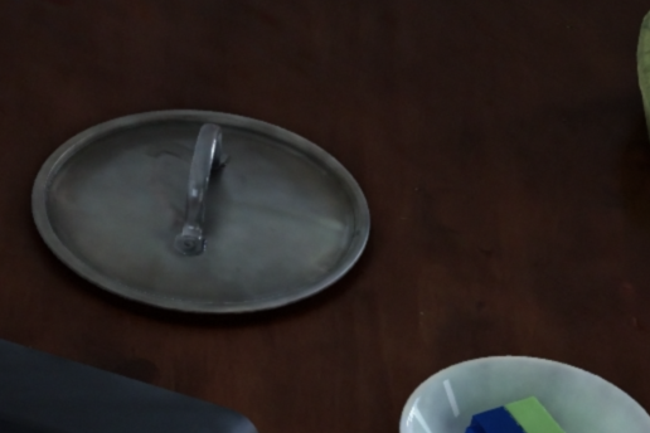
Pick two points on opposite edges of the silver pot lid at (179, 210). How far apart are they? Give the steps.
Physical span ≈ 19.2 cm
Edges: (31, 199), (370, 225)
Apparent span = √((370 − 31)² + (225 − 199)²) = 340 px
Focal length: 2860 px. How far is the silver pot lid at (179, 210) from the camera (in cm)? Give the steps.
Distance = focal length × physical span ÷ apparent span = 2860 × 19.2 ÷ 340 = 161.5 cm
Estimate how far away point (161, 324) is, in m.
1.550
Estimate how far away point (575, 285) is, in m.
1.617
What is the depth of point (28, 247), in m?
1.590
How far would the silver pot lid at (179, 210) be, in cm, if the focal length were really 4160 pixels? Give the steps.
Distance = focal length × physical span ÷ apparent span = 4160 × 19.2 ÷ 340 = 234.9 cm
